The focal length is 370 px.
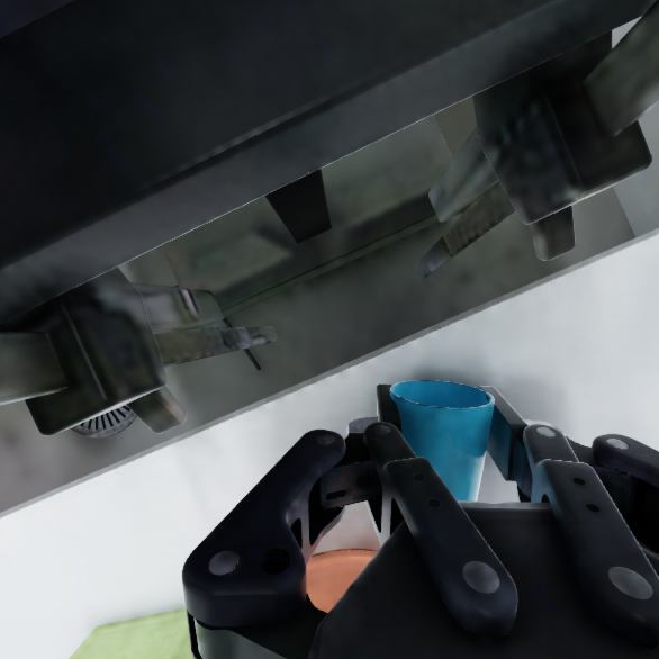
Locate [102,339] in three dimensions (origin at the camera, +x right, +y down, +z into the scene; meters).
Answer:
(-0.074, 0.003, 0.123)

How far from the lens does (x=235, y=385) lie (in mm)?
854

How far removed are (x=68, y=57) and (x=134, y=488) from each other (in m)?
0.183

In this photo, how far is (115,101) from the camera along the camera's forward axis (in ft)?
0.232

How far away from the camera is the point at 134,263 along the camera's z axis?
0.866 meters

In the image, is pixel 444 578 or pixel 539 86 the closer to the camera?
pixel 444 578

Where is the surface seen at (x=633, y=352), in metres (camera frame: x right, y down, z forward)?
(0.146, 0.011, 0.171)

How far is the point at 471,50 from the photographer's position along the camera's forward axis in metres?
0.070

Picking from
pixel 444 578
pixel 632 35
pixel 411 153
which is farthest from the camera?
pixel 411 153

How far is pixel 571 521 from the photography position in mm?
75

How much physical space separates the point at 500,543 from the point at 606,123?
0.117 metres

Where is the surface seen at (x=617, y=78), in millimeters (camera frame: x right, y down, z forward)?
(77, -67, 94)

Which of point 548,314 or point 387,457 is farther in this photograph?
point 548,314

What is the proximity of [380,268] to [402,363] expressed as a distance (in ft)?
2.206

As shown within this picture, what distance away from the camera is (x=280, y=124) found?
6.9 centimetres

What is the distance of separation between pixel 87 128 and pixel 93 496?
0.185 m

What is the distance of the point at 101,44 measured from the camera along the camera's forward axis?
0.232ft

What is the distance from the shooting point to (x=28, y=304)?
0.095 metres

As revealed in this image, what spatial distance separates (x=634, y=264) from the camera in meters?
0.170

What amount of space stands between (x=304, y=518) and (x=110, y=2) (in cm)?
12.1

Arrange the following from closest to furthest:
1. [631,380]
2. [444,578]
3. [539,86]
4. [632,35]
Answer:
1. [444,578]
2. [632,35]
3. [539,86]
4. [631,380]

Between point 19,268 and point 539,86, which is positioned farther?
point 539,86

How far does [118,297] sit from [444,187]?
0.589 feet
